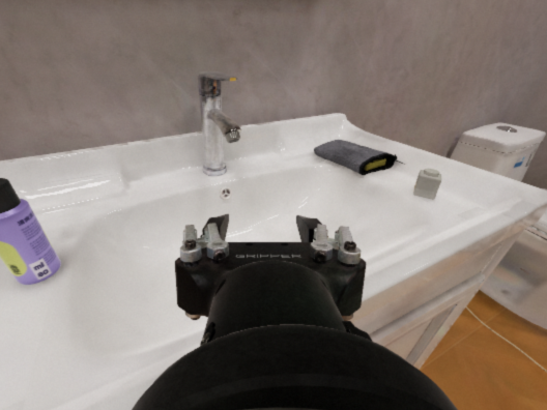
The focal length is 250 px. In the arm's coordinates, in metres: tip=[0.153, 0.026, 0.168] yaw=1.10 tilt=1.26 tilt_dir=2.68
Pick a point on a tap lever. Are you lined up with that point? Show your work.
Tap lever: pixel (205, 81)
Spot straight below the gripper: (261, 304)
Error right in the picture ≈ -0.096 m
Error up in the picture ≈ 0.287 m
Picture right, in the arm's axes = (cos(yaw), sin(yaw)) = (cos(1.10), sin(1.10)) = (0.454, 0.891)
Picture up, in the arm's axes = (-sin(yaw), cos(yaw)) = (-0.891, 0.454)
Move = error right × picture right + error up × picture up = -0.096 × (0.454, 0.891) + 0.287 × (-0.891, 0.454) = (-0.299, 0.045) m
Goal = tip + move = (0.153, 0.026) + (-0.299, 0.045) = (-0.146, 0.071) m
Distance to move = √((-0.299)² + 0.045²) = 0.302 m
Lined up (within 0.02 m)? 0.302 ≥ 0.02, so no
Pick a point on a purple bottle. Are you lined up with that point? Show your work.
Purple bottle: pixel (30, 256)
Spot straight below the gripper: (261, 304)
Error right in the picture ≈ -0.258 m
Error up in the picture ≈ 0.001 m
Picture right, in the arm's axes = (cos(yaw), sin(yaw)) = (cos(1.10), sin(1.10)) = (0.454, 0.891)
Picture up, in the arm's axes = (-sin(yaw), cos(yaw)) = (-0.891, 0.454)
Move = error right × picture right + error up × picture up = -0.258 × (0.454, 0.891) + 0.001 × (-0.891, 0.454) = (-0.118, -0.229) m
Goal = tip + move = (0.153, 0.026) + (-0.118, -0.229) = (0.035, -0.203) m
Distance to move = √((-0.118)² + (-0.229)²) = 0.258 m
Lined up (within 0.02 m)? 0.258 ≥ 0.02, so no
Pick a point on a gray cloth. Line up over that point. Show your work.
Gray cloth: pixel (342, 155)
Spot straight below the gripper: (261, 304)
Error right in the picture ≈ 0.183 m
Error up in the picture ≈ 0.339 m
Picture right, in the arm's axes = (cos(yaw), sin(yaw)) = (cos(1.10), sin(1.10)) = (0.454, 0.891)
Picture up, in the arm's axes = (-sin(yaw), cos(yaw)) = (-0.891, 0.454)
Move = error right × picture right + error up × picture up = 0.183 × (0.454, 0.891) + 0.339 × (-0.891, 0.454) = (-0.219, 0.317) m
Goal = tip + move = (0.153, 0.026) + (-0.219, 0.317) = (-0.066, 0.343) m
Distance to move = √((-0.219)² + 0.317²) = 0.385 m
Lined up before the move (within 0.02 m)? 0.385 ≥ 0.02, so no
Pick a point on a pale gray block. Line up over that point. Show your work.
Pale gray block: pixel (425, 187)
Spot straight below the gripper: (261, 304)
Error right in the picture ≈ 0.284 m
Error up in the picture ≈ 0.194 m
Picture right, in the arm's axes = (cos(yaw), sin(yaw)) = (cos(1.10), sin(1.10)) = (0.454, 0.891)
Picture up, in the arm's axes = (-sin(yaw), cos(yaw)) = (-0.891, 0.454)
Move = error right × picture right + error up × picture up = 0.284 × (0.454, 0.891) + 0.194 × (-0.891, 0.454) = (-0.044, 0.341) m
Goal = tip + move = (0.153, 0.026) + (-0.044, 0.341) = (0.109, 0.367) m
Distance to move = √((-0.044)² + 0.341²) = 0.344 m
Lined up before the move (within 0.02 m)? 0.344 ≥ 0.02, so no
